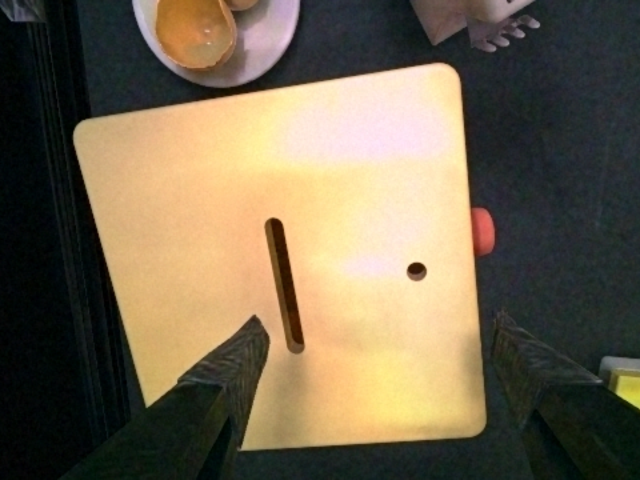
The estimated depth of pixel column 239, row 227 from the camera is 16 centimeters.
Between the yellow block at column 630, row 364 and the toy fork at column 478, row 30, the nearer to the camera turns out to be the toy fork.
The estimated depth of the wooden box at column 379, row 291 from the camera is 15 centimeters.
